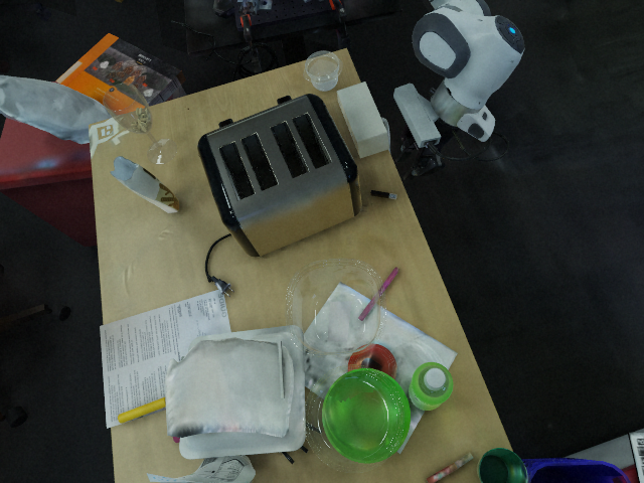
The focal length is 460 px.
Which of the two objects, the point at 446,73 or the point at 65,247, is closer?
the point at 446,73

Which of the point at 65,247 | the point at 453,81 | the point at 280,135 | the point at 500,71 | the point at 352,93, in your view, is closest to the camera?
the point at 500,71

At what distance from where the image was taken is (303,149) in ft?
3.03

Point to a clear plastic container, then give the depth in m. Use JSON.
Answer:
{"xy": [329, 294], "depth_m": 0.981}

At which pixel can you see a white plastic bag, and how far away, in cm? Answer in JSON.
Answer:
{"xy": [66, 104], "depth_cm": 134.9}

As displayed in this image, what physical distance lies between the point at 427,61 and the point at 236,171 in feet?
1.57

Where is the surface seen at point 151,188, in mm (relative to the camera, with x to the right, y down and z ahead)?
(-365, -113, 1009)

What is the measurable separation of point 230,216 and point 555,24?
206.1 cm

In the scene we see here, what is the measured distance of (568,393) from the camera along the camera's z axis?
59.64 inches

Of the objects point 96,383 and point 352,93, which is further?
point 96,383

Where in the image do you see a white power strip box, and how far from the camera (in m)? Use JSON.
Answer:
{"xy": [363, 119], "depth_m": 1.095}

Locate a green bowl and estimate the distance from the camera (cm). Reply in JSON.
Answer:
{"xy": [360, 423], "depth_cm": 79.9}

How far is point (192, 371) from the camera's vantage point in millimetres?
853

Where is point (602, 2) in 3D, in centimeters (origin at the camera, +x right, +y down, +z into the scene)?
(135.5, -115.5, 217.8)

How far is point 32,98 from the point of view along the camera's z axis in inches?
50.84

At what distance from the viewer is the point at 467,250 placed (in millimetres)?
1767

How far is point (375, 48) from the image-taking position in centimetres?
224.6

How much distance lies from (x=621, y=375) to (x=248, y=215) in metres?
1.40

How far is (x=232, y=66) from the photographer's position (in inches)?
91.30

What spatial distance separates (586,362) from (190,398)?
1350 millimetres

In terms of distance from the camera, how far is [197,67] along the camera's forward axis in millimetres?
2347
